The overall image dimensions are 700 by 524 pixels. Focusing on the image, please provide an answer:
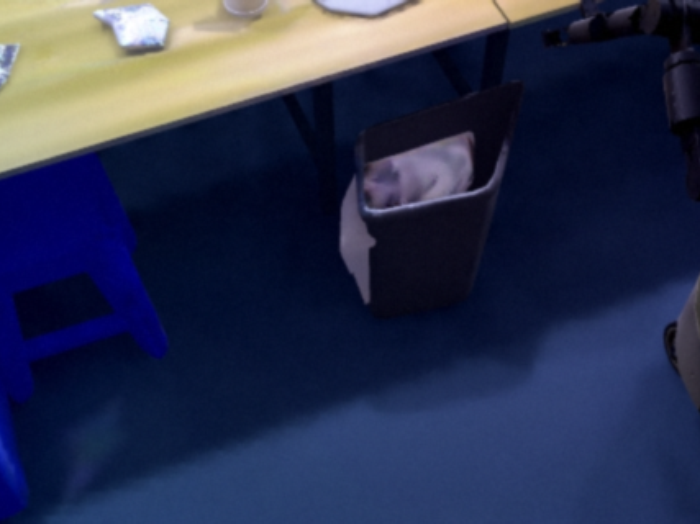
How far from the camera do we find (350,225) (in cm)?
211.3

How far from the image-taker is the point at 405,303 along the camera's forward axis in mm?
2412

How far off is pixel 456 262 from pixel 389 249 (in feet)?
0.67

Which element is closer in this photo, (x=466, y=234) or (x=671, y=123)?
(x=671, y=123)

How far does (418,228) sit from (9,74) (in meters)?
0.91

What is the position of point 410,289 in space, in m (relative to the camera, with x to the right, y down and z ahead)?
(0.148, 0.066, 2.357)

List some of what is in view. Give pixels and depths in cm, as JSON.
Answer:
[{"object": "black waste bin", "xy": [420, 256], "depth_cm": 224.2}]

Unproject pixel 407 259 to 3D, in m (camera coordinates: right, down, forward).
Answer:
(0.133, -0.006, 2.240)

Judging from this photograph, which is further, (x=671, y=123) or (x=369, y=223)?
(x=369, y=223)

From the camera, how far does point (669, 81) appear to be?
1.47m

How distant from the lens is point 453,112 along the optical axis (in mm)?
2255

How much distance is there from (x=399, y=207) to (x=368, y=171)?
0.491 ft

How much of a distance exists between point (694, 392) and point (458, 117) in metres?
0.82

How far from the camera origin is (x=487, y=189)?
2.09 metres

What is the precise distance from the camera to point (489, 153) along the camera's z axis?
2.44 m

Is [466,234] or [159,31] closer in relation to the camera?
[159,31]

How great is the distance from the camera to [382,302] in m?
2.38

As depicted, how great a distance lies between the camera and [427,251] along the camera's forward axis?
2230 mm
